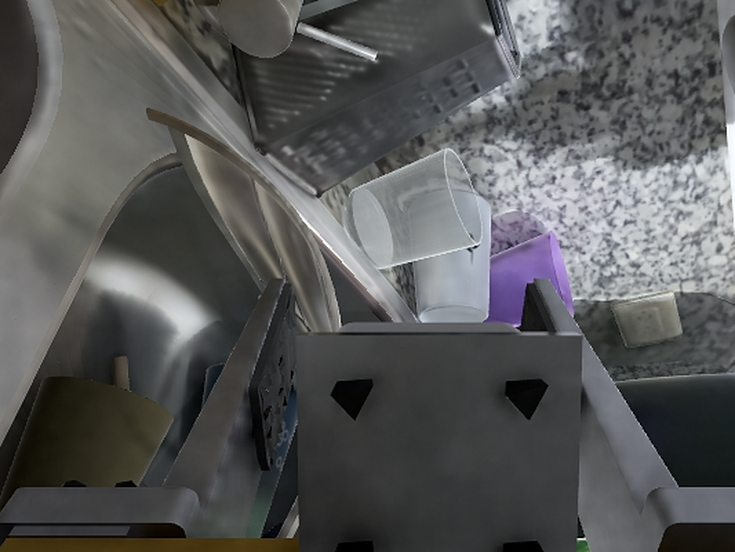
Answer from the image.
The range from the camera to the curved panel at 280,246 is 25.6 cm.
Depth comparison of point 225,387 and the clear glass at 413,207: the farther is the clear glass at 413,207.
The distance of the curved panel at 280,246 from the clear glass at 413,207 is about 20.3 cm.
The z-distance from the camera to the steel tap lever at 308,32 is 31.1 cm.
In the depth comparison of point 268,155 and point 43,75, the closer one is point 43,75.
